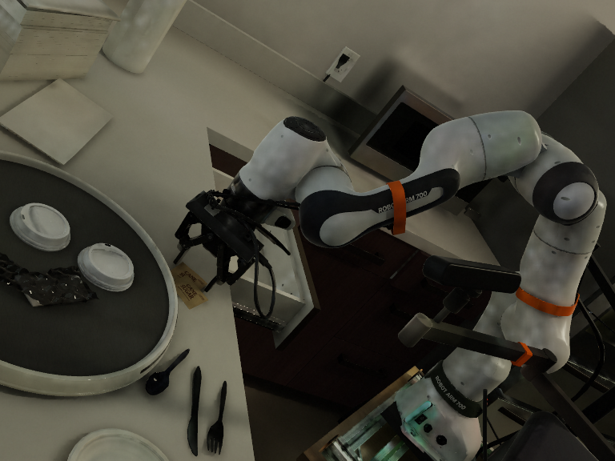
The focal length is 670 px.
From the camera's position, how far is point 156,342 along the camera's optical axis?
3.255 ft

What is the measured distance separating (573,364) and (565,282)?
1024 mm

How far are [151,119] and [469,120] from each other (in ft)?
2.55

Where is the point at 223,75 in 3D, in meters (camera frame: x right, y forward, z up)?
(-0.257, 2.061, 0.476)

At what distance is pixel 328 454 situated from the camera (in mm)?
1309

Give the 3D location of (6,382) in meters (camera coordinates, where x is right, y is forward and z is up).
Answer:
(-0.358, 0.793, -0.180)

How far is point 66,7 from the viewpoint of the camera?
1.28m

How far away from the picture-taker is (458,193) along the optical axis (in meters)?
2.35

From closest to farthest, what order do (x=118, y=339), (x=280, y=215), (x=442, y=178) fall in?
1. (x=118, y=339)
2. (x=442, y=178)
3. (x=280, y=215)

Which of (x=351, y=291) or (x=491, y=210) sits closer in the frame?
(x=351, y=291)

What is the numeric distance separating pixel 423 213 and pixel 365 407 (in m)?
0.91

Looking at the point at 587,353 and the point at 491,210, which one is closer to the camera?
the point at 587,353

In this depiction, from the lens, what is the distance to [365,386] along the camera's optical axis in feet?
8.31

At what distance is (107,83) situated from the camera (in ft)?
5.08

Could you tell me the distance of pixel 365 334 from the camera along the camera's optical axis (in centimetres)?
234.5

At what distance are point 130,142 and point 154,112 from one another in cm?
19.5

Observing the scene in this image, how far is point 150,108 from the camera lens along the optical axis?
1.59m
